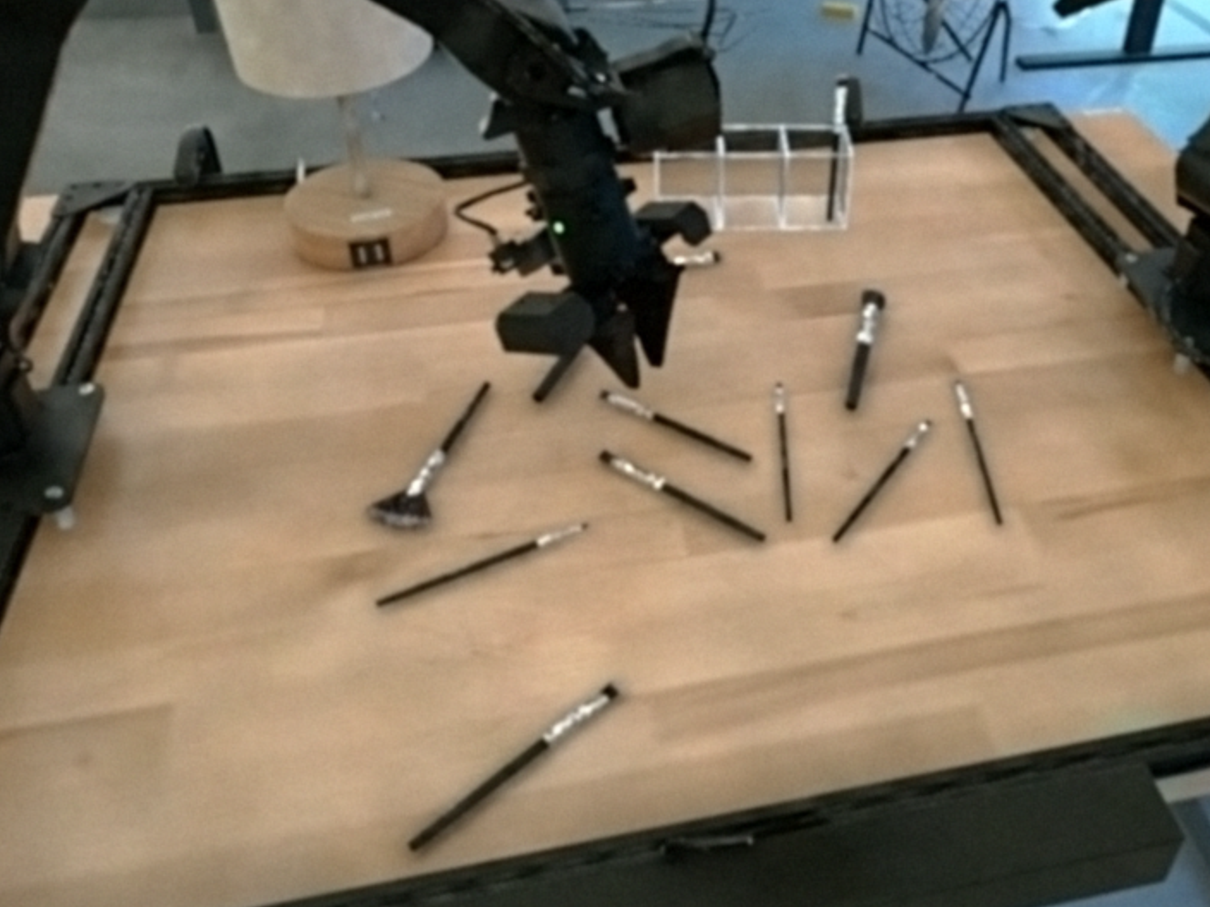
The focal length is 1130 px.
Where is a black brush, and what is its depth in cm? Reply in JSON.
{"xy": [433, 827], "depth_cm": 56.8}
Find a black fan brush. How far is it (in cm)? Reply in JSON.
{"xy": [409, 509], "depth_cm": 74.4}
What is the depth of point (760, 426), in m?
0.830
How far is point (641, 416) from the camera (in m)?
0.834
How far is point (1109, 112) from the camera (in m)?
1.280
